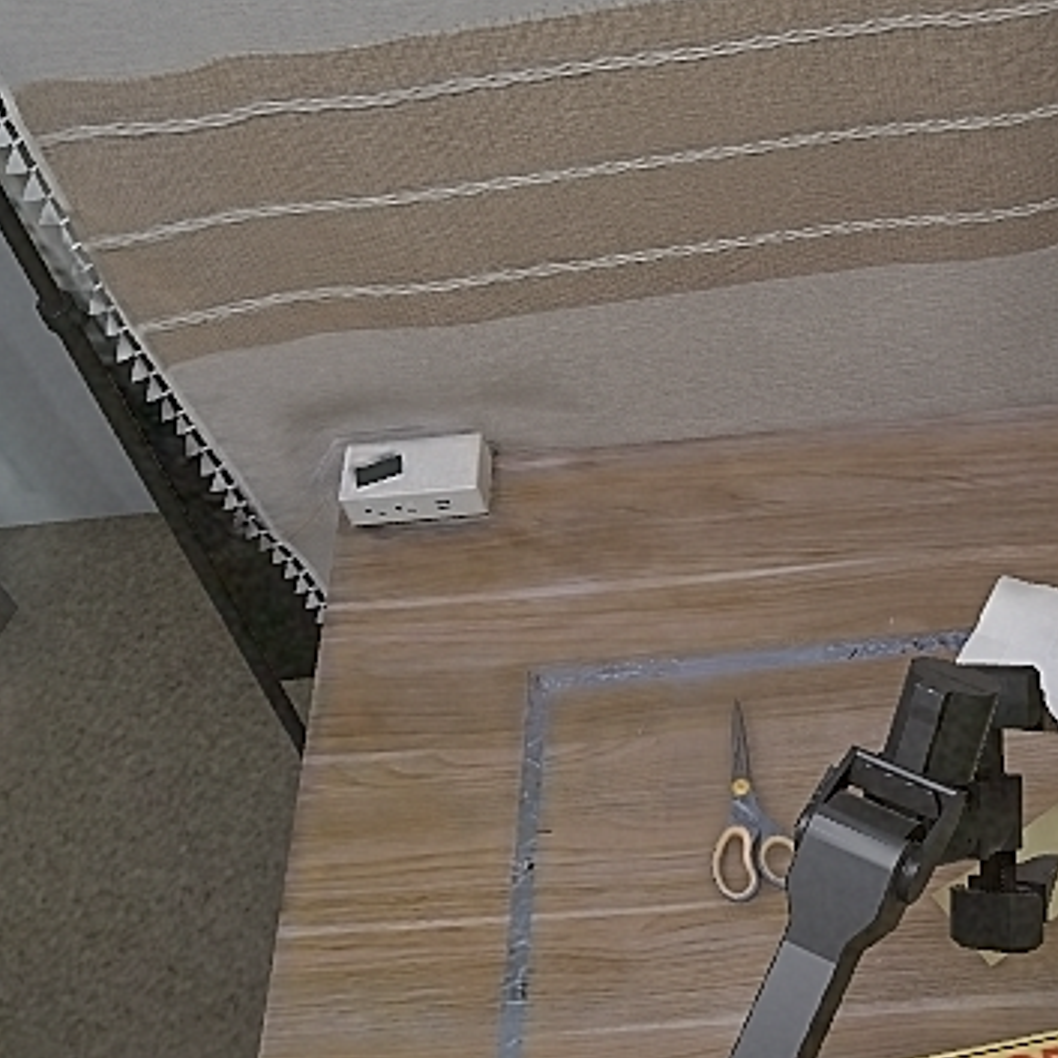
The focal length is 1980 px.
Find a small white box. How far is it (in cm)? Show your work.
Pixel: (367, 490)
Edge pixels: (341, 487), (491, 473)
Span in pixels = √((491 − 341)² + (487 − 473)²) = 151 px
Physical span ≈ 14.6 cm
Depth = focal length × physical span / span in pixels = 1980 × 14.6 / 151 = 191.4 cm
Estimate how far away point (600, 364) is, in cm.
188.9
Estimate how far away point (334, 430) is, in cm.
199.2
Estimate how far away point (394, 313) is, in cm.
180.7
